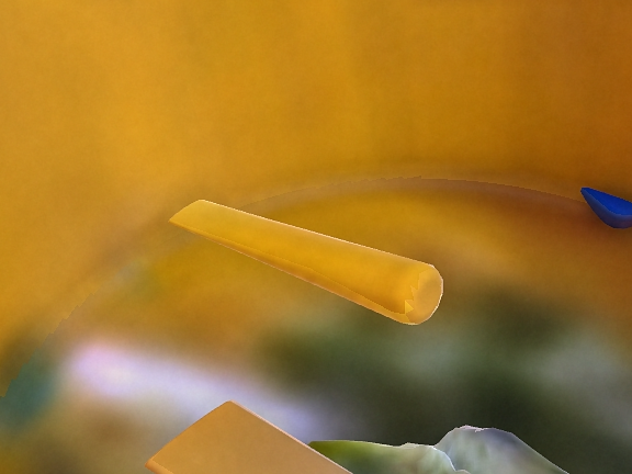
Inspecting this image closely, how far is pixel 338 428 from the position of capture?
0.26 metres

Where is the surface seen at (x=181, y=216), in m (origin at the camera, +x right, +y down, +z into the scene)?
(-0.045, -0.007, 0.293)

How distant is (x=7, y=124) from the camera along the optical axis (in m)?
0.28

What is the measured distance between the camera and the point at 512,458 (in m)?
0.22

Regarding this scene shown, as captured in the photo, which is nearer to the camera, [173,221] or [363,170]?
[173,221]

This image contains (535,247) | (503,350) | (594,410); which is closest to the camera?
(594,410)

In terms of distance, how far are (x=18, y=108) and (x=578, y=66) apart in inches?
7.71

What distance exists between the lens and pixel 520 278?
30.6 centimetres

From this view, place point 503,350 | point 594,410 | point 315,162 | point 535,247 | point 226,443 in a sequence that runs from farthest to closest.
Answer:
point 315,162 > point 535,247 > point 503,350 > point 594,410 > point 226,443

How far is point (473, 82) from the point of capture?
1.079ft

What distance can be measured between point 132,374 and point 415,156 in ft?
0.46

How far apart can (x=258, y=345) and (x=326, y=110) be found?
101 millimetres

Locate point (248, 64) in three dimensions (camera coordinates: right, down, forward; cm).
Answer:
(-2.5, -6.5, 32.5)

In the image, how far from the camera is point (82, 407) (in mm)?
277

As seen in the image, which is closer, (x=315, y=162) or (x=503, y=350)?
(x=503, y=350)

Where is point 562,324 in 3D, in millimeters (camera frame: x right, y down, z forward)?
(83, 29, 289)

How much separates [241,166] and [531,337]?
0.13 m

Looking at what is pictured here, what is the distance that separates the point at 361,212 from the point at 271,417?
0.10 meters

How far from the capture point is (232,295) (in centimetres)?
31.0

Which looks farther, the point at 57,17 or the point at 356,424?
the point at 57,17

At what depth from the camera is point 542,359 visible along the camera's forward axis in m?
0.28

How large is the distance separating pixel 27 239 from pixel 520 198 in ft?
0.60

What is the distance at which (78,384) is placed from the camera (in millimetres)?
284
